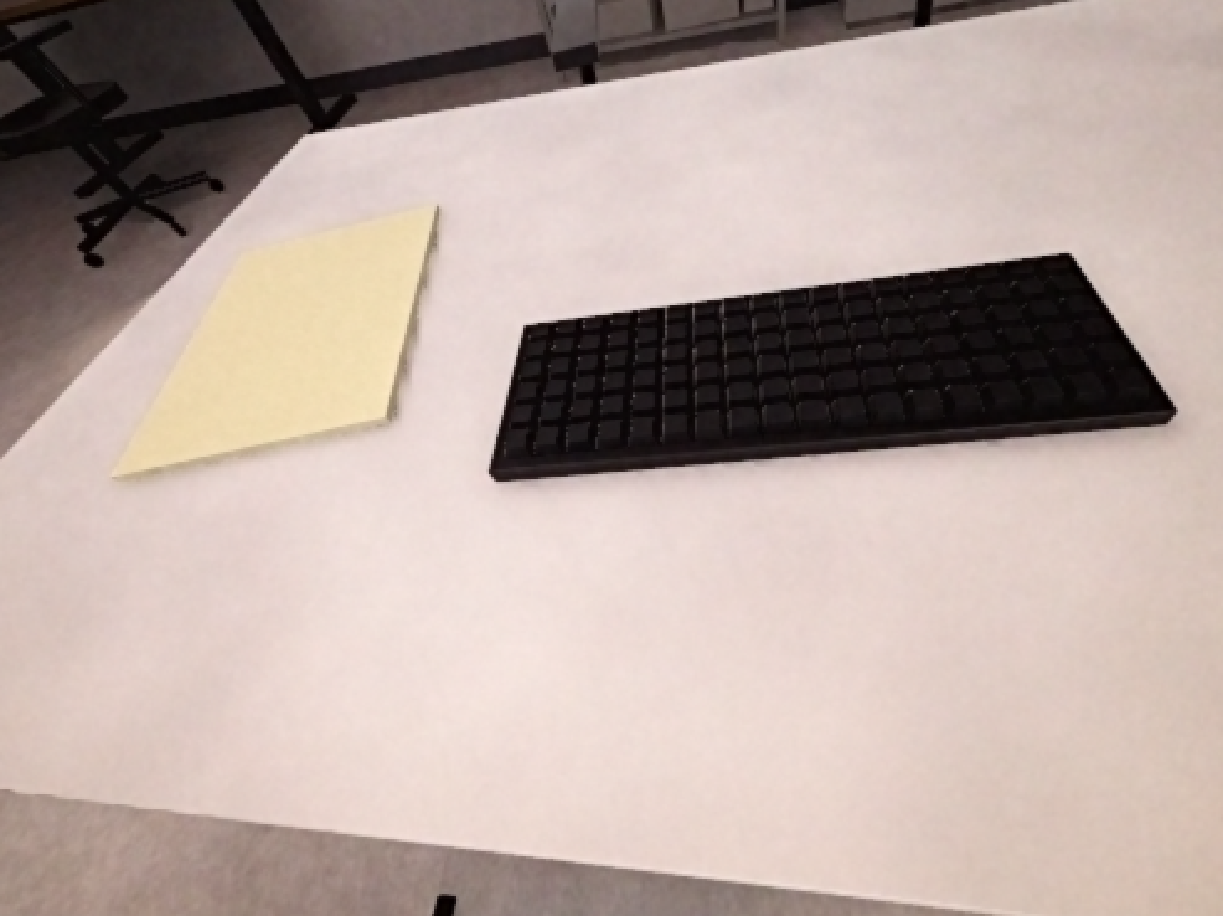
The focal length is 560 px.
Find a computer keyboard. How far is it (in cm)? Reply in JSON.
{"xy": [787, 353], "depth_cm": 33.8}
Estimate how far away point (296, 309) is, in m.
0.48
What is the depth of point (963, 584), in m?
0.25
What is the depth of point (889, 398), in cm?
29.7
